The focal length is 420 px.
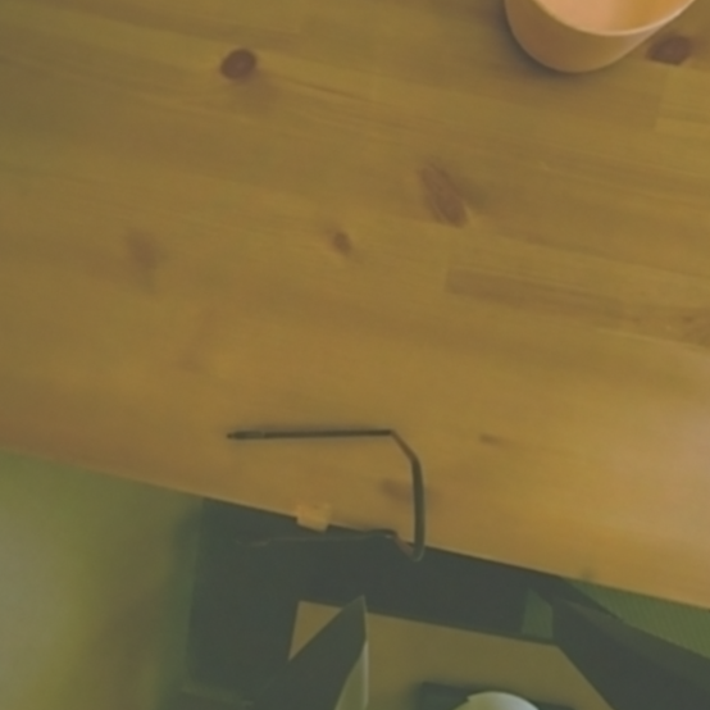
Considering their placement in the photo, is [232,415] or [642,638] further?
[232,415]

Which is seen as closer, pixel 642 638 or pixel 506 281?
pixel 642 638

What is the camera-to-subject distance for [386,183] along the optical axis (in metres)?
0.34

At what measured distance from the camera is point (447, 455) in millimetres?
299

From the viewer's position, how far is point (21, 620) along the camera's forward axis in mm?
411

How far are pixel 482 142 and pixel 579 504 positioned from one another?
270mm

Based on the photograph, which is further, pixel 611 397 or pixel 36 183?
pixel 36 183

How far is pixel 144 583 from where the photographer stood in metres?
0.68

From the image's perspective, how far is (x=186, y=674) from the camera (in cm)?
88.9

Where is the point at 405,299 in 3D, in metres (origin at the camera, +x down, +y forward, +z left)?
(-0.028, 0.325, -0.037)

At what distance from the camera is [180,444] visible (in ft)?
0.99

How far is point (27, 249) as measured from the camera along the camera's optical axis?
335mm

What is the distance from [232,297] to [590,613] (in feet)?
0.95

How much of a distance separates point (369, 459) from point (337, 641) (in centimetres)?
21.1

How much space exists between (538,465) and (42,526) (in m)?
0.54

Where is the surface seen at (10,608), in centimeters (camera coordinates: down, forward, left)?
(28.6, 40.0, 37.9)

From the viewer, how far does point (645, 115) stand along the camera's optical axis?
353 millimetres

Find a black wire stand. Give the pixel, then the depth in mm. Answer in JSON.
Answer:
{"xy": [418, 550], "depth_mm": 165}
